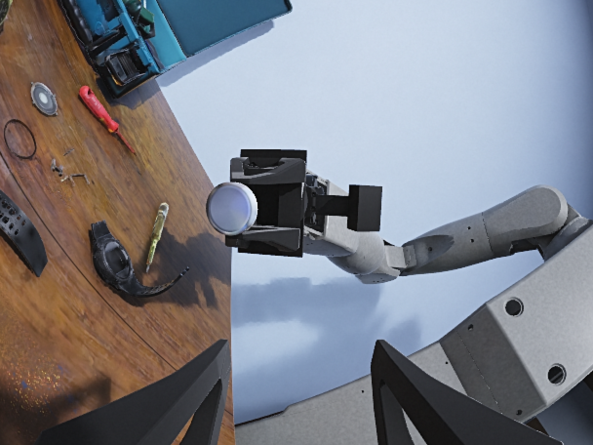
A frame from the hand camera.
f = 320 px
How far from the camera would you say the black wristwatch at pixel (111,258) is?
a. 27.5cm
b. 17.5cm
a
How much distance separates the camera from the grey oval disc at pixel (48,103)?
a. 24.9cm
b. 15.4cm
a
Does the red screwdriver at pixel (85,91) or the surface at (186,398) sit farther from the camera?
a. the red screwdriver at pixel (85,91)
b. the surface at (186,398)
a
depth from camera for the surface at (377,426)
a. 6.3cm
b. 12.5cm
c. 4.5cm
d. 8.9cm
d
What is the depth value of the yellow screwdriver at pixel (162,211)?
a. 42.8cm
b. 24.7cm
a
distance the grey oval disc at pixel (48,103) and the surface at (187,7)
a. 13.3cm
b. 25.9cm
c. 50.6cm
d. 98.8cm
c
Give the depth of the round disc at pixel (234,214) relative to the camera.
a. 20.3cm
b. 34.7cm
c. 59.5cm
a
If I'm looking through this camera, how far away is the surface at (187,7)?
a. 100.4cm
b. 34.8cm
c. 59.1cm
c
